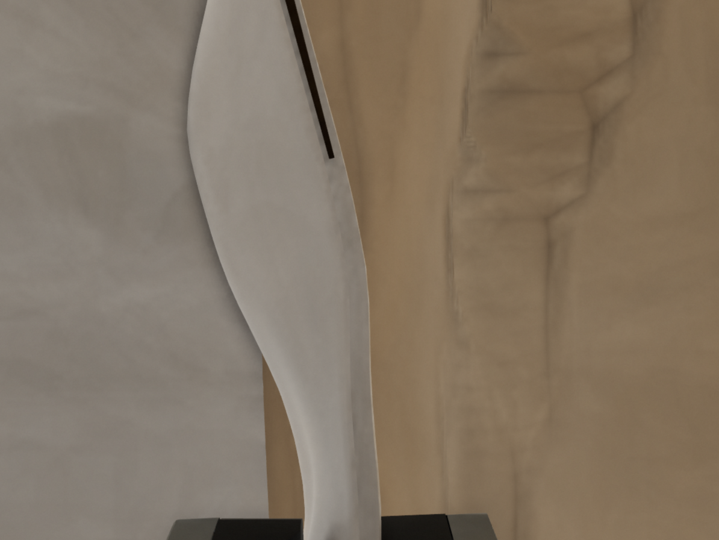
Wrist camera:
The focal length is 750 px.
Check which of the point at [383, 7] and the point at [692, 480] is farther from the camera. The point at [383, 7] is further.
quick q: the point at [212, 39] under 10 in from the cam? Yes
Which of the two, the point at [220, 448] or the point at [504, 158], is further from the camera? The more distant is the point at [220, 448].
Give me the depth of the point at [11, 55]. Somewhere near 4.8 in.
